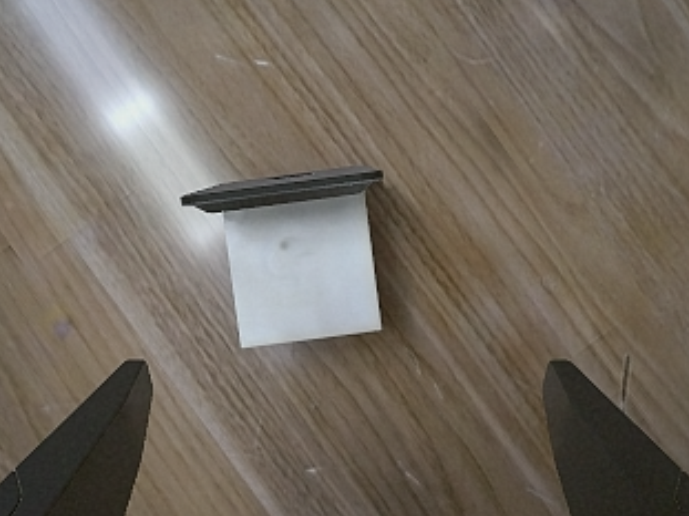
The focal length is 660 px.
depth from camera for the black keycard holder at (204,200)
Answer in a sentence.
The black keycard holder at (204,200) lies at roughly 19.9 cm from the camera.
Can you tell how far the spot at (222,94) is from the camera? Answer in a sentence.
The distance between the lens and the spot at (222,94) is 29.5 cm.
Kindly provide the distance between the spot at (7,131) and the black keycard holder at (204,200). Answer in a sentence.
Measured point to point, the spot at (7,131) and the black keycard holder at (204,200) are 14.8 cm apart.
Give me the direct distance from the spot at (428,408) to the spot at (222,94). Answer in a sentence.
The distance separating the spot at (428,408) and the spot at (222,94) is roughly 17.1 cm.
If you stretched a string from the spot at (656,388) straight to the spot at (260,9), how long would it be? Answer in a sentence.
Going straight from the spot at (656,388) to the spot at (260,9) covers 25.0 cm.
